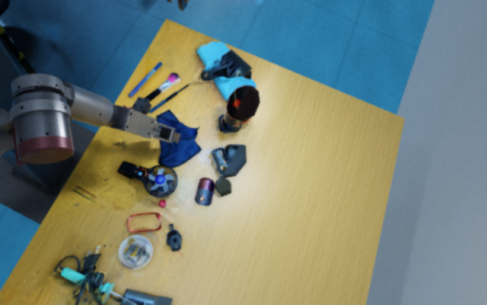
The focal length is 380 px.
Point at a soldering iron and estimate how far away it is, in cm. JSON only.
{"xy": [97, 275], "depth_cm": 74.4}
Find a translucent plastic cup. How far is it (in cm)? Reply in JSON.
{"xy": [141, 245], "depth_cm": 81.8}
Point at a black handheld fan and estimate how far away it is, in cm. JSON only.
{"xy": [141, 172], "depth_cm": 86.0}
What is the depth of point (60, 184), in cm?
151.8
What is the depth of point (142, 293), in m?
0.776
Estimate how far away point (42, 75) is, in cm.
50.3
